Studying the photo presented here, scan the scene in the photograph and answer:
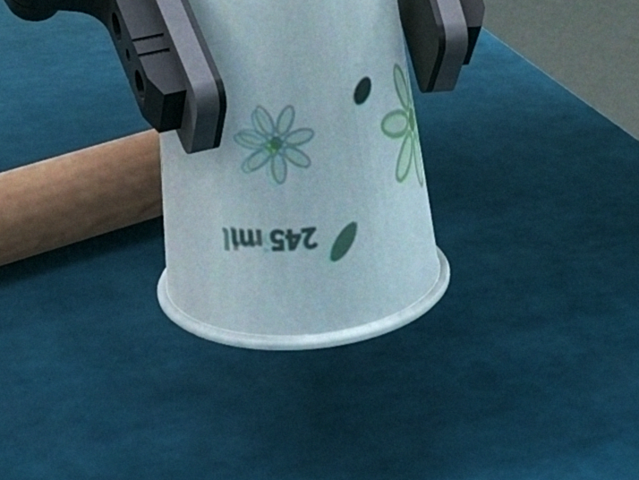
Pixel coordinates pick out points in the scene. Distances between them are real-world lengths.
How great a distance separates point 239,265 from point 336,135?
3.7 centimetres

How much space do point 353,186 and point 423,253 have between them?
3.1 cm

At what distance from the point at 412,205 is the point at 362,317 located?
2.9 centimetres

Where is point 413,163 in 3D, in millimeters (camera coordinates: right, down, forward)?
(22, -18, 471)

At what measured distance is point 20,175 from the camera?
0.60 metres

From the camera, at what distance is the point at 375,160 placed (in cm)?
45.8

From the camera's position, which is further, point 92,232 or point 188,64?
point 92,232

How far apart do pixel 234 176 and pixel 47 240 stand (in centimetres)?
16.1

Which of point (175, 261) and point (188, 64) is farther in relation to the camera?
point (175, 261)

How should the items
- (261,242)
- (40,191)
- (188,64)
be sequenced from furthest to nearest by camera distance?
1. (40,191)
2. (261,242)
3. (188,64)

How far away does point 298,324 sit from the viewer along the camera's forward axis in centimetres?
46.2

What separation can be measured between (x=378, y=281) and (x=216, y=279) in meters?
0.04

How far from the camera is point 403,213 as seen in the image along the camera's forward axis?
46.7cm

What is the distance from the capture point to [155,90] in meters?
0.43

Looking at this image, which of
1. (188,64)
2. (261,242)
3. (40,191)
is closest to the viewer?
(188,64)

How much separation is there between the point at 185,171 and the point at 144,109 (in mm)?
29

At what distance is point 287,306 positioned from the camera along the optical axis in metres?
0.46

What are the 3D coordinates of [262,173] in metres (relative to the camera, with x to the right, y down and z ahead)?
(-0.013, -0.015, 0.451)

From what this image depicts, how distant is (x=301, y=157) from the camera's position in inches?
17.72

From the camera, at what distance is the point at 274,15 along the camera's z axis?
440mm

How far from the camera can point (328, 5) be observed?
0.44 m

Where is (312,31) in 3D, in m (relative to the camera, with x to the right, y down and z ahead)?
(-0.001, -0.045, 0.442)
